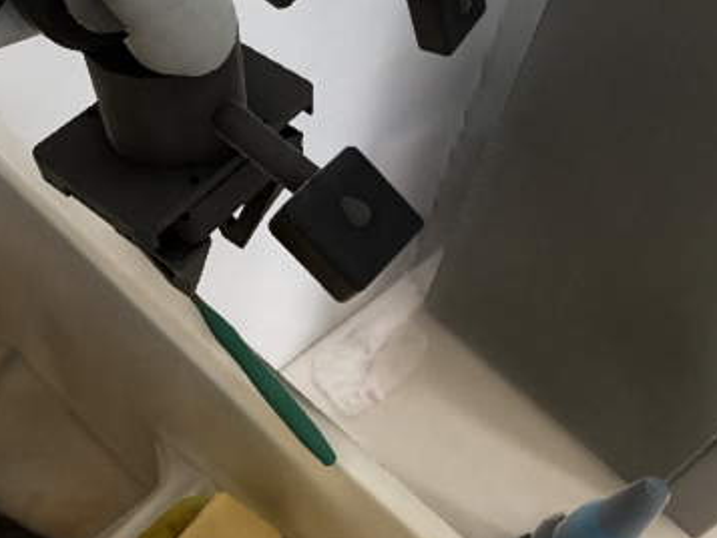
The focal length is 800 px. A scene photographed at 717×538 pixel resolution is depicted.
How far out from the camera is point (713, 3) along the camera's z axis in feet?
3.186

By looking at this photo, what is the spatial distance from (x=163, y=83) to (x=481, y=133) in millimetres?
1246

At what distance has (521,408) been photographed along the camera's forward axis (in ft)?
4.949

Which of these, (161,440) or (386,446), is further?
(386,446)

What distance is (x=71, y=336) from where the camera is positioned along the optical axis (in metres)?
0.579

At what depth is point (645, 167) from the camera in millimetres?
1132

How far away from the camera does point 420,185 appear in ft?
4.618

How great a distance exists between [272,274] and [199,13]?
3.058 ft

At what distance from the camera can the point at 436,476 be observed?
54.36 inches

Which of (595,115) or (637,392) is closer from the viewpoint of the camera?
(595,115)

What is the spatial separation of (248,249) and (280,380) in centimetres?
64.8

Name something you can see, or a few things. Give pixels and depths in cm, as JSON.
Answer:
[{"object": "crumpled wrapper", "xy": [374, 370], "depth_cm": 147.9}, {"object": "green toothbrush", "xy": [215, 322], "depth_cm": 44.4}]

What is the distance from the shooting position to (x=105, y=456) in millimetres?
658

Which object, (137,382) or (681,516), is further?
(681,516)

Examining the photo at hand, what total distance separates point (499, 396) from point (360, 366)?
274mm

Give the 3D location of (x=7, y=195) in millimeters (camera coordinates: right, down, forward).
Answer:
(-231, -48, 524)

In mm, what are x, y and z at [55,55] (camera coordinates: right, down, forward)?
(-236, -165, 626)

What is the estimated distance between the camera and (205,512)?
1.529 feet
